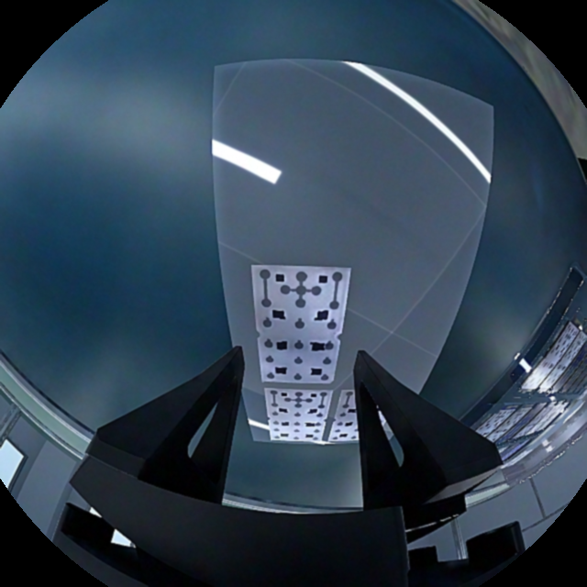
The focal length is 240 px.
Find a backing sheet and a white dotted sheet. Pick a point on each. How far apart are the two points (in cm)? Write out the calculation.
Backing sheet: pixel (430, 181), depth ≈ 8.2 cm
White dotted sheet: pixel (297, 350), depth ≈ 12.7 cm
Offset in the image plane ≈ 9.6 cm
Depth offset = 12.7 - 8.2 = 4.5 cm
Total distance = √(offset in the image plane² + depth offset²) = √(9.6² + 4.5²) = 10.6 cm
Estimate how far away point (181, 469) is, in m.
0.05
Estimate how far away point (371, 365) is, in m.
0.09
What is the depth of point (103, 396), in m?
0.19
